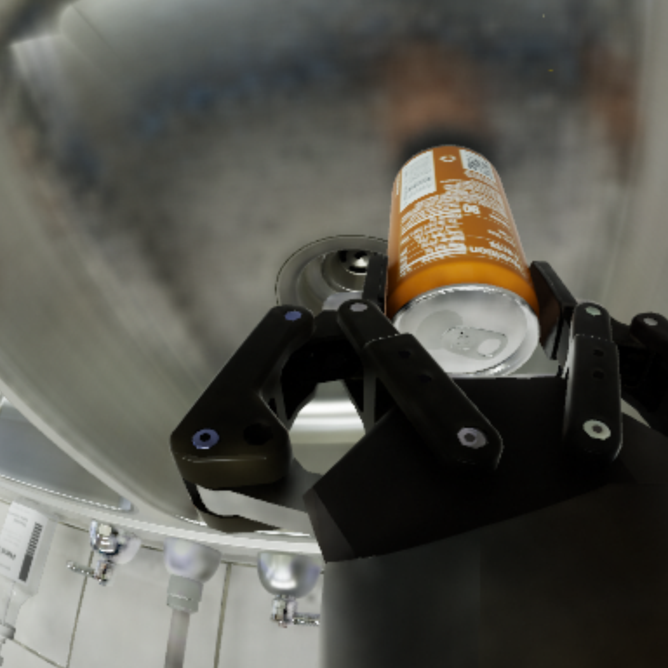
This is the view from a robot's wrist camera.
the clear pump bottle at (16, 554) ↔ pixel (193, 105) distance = 522 millimeters.
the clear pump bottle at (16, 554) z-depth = 381 millimeters.
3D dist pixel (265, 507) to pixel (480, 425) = 44 millimeters.
